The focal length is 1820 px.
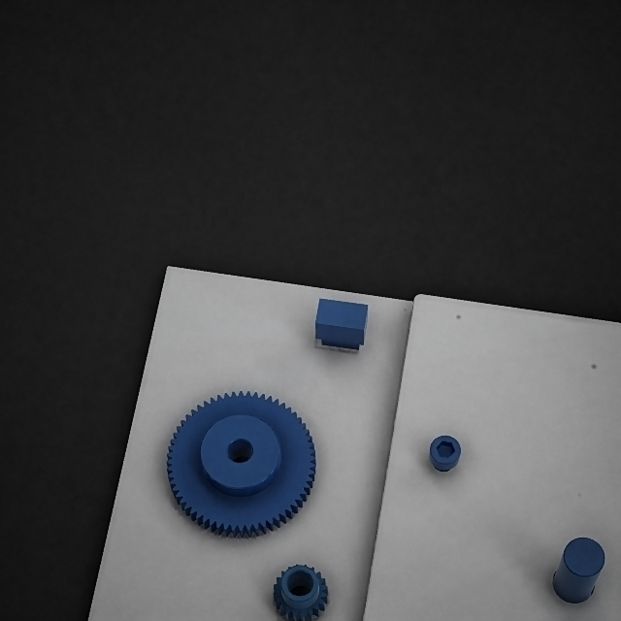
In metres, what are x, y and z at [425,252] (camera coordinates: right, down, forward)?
(0.052, -0.026, 0.825)

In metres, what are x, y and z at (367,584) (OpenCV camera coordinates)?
(0.023, 0.113, 0.754)

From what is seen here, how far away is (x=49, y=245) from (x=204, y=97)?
10.4cm

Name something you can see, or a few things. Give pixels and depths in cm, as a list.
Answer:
- small blue toothed cylinder (296, 573): 73.9 cm
- blue short peg (568, 584): 71.7 cm
- blue block (341, 320): 77.6 cm
- large blue gear (256, 493): 76.1 cm
- small blue fastener (444, 453): 75.2 cm

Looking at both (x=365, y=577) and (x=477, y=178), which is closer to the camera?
(x=365, y=577)

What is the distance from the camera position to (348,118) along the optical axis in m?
0.855

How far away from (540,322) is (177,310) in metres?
0.160

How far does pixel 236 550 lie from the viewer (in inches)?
29.97

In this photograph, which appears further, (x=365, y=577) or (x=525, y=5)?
(x=525, y=5)

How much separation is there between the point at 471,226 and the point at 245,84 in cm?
12.9

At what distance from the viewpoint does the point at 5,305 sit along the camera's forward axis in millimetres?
818

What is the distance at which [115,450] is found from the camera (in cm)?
78.7

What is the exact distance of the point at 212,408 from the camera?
77.8 centimetres

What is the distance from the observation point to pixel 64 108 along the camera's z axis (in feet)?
2.823

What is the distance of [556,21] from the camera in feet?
2.874

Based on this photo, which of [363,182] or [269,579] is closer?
[269,579]

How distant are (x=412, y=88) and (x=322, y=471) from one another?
0.198 meters

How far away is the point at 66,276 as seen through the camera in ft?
2.701
